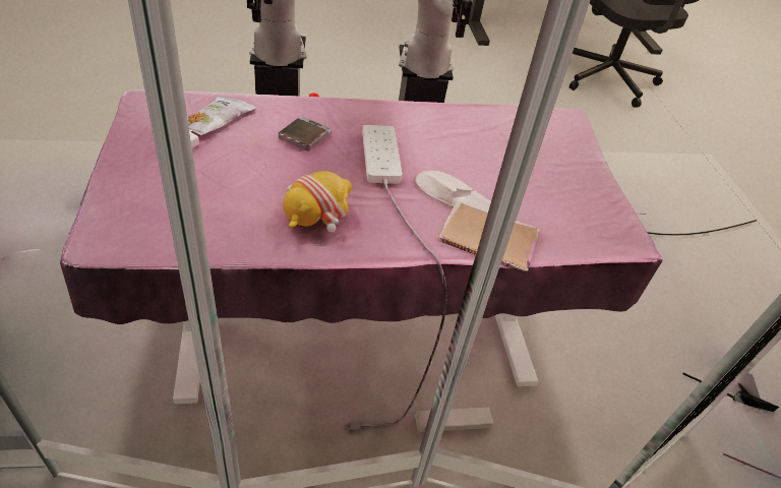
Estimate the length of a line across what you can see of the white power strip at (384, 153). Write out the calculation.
Real size ~ 9.4 cm
Edge pixels: (365, 156), (398, 152)
Apparent size = sqrt((398 - 365)**2 + (156 - 152)**2) = 33 px
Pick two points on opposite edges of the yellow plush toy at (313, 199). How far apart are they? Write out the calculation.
Real size ~ 14.8 cm
Edge pixels: (283, 196), (346, 203)
Apparent size = sqrt((346 - 283)**2 + (203 - 196)**2) = 63 px
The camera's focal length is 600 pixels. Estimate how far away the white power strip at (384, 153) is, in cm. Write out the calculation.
Distance = focal length * real size / apparent size = 600 * 9.4 / 33 = 170.9 cm
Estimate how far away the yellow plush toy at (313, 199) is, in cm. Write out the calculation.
Distance = focal length * real size / apparent size = 600 * 14.8 / 63 = 141.0 cm
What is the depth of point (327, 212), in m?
1.390
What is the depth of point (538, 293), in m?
1.486
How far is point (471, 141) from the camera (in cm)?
176.4
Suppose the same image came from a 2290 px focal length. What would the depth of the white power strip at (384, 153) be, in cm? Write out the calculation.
Distance = focal length * real size / apparent size = 2290 * 9.4 / 33 = 652.3 cm
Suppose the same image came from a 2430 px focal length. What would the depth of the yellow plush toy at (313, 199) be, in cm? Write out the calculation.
Distance = focal length * real size / apparent size = 2430 * 14.8 / 63 = 570.9 cm
